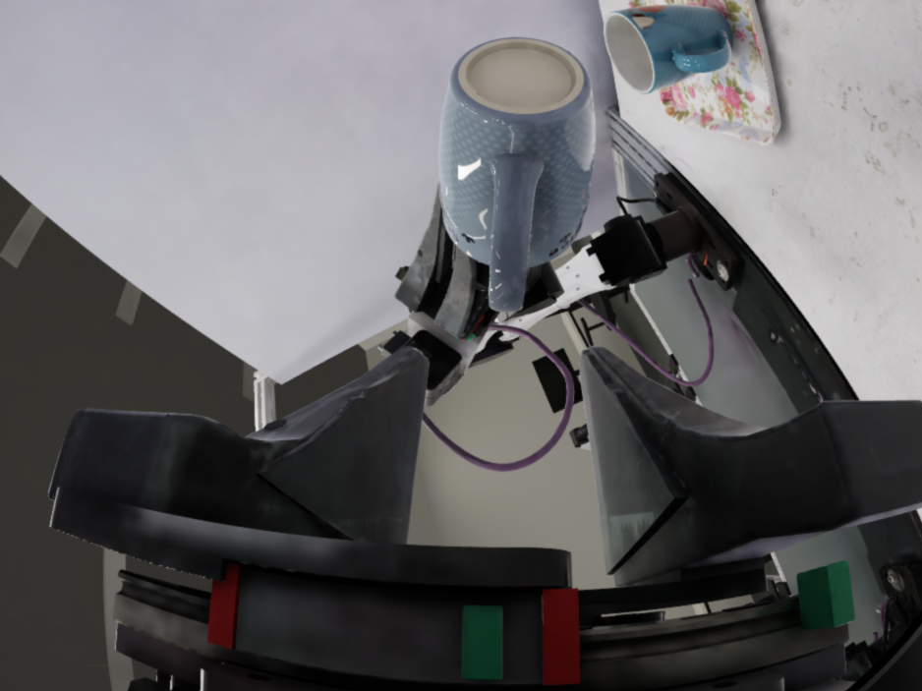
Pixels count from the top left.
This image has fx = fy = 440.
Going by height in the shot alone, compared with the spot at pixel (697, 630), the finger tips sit higher.
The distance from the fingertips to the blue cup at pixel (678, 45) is 32 centimeters.
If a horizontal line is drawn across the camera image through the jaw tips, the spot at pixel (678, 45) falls above it.
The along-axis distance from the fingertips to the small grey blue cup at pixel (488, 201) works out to 5 centimeters.
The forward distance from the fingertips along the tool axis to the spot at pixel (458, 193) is 6 centimeters.
